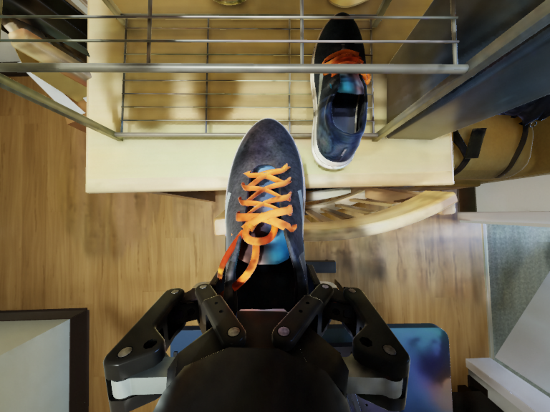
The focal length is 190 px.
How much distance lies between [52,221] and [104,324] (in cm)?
73.3

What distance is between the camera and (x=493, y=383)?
3.393ft

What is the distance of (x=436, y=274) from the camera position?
1199 mm

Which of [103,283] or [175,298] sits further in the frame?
[103,283]

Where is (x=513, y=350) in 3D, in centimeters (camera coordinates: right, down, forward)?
(142.2, 86.6, 112.1)

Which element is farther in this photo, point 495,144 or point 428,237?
point 428,237

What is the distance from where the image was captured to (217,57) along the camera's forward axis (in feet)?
1.51

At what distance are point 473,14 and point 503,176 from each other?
3.064ft

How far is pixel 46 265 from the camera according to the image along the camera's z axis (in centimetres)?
118.6

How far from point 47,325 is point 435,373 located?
1701 millimetres

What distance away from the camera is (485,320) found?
3.909 ft

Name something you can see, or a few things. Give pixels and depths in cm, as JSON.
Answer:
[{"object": "chair", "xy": [379, 222], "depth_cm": 34.6}, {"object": "navy sneaker", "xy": [334, 94], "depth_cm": 32.0}, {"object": "grey metal shoe rack", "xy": [519, 30], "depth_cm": 18.1}]

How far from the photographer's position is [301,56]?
0.761 ft

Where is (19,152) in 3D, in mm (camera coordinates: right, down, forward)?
(-1643, -343, 1208)

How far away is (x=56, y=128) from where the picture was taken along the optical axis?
3.987 ft

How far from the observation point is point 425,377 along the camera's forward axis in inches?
15.19

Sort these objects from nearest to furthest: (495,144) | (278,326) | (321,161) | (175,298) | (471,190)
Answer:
1. (278,326)
2. (175,298)
3. (321,161)
4. (495,144)
5. (471,190)

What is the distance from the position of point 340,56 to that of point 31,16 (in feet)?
1.40
